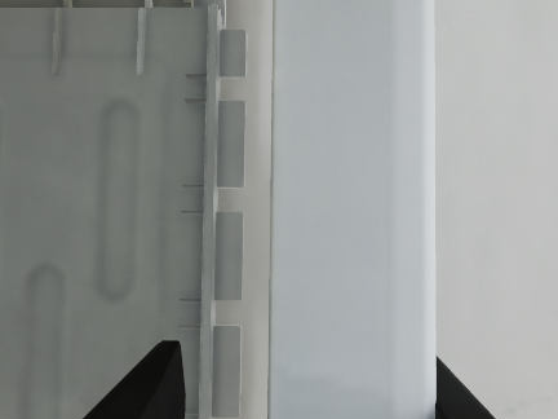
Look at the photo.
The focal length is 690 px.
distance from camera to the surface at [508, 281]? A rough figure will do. 50cm
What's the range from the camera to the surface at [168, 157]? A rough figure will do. 44cm
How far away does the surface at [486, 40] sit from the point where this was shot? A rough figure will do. 51cm
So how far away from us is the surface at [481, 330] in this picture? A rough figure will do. 50cm
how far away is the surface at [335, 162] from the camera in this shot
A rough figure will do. 8cm
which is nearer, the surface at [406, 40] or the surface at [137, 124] The surface at [406, 40]
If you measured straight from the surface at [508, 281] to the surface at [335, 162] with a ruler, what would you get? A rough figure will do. 45cm
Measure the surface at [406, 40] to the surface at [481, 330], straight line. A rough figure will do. 45cm
